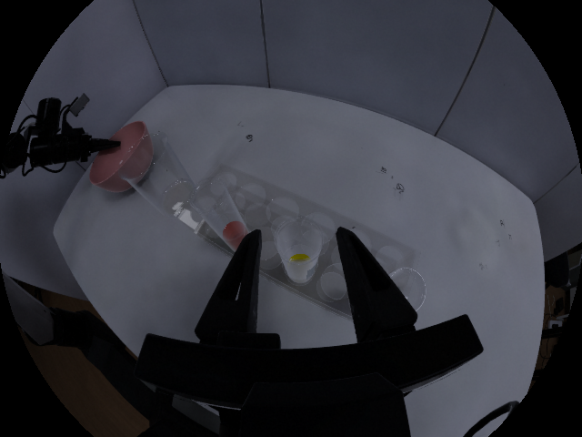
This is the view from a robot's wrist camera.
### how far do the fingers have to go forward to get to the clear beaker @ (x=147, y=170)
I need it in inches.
Still 3.4 in.

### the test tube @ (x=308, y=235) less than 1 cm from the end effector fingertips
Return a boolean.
False

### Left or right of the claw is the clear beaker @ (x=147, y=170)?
Going by the photo, left.

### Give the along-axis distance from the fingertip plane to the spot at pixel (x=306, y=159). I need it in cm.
Roughly 21.4 cm ahead of the tips.

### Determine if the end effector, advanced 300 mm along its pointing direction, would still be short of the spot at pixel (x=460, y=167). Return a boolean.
False

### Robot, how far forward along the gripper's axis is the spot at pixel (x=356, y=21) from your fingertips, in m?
Something like 0.275 m.

